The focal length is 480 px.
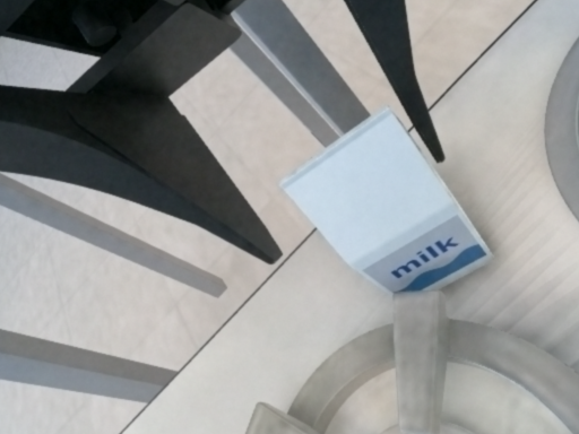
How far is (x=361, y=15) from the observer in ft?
0.399

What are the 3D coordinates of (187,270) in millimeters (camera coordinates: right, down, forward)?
(-187, 98, 865)

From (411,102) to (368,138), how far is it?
0.018m

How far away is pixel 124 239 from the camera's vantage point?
764 millimetres

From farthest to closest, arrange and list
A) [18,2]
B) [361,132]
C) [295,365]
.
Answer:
[295,365] > [361,132] > [18,2]

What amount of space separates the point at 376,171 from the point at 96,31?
89 millimetres

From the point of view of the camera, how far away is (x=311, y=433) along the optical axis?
0.571ft

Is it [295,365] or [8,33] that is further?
[295,365]

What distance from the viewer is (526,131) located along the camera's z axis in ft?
0.660

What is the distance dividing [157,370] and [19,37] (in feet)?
1.576

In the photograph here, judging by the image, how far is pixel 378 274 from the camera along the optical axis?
0.557ft

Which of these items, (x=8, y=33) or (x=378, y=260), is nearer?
(x=8, y=33)

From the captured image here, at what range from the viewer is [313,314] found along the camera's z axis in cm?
22.1

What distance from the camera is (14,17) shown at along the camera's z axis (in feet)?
0.356

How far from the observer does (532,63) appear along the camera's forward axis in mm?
213

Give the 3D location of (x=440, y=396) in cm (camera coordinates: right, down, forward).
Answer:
(4.9, 5.8, 15.8)

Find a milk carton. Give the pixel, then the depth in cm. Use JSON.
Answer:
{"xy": [376, 196], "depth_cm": 14.8}

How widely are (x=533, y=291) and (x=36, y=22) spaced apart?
18.3 cm
